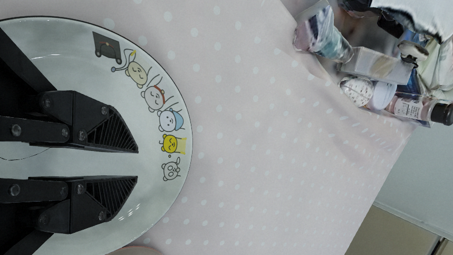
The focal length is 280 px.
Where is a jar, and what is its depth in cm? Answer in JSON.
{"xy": [423, 108], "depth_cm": 48.4}
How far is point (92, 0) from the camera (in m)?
0.232
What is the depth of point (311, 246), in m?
0.581
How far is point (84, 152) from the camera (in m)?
0.256
